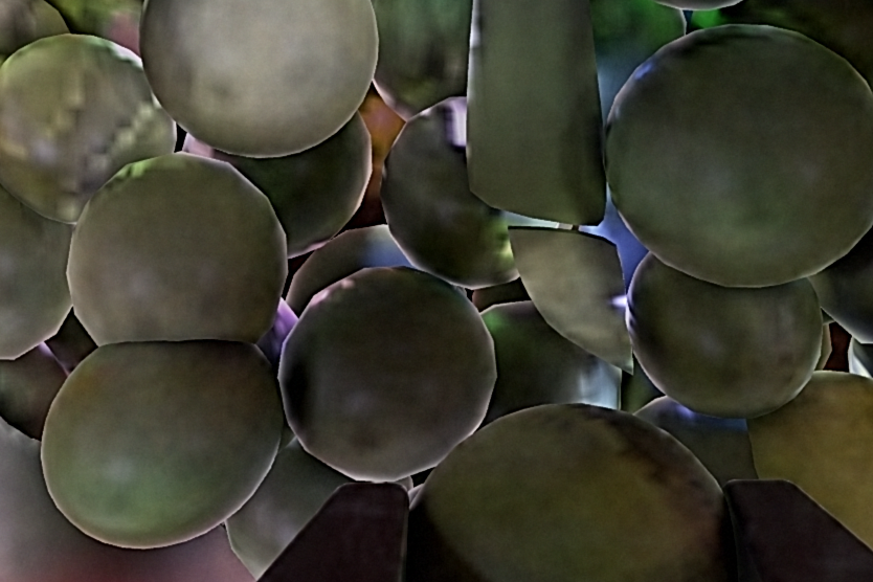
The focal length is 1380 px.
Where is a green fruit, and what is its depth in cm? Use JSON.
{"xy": [122, 483], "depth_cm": 11.3}
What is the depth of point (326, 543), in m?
0.07
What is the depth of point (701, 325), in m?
0.12
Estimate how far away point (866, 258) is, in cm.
12.4
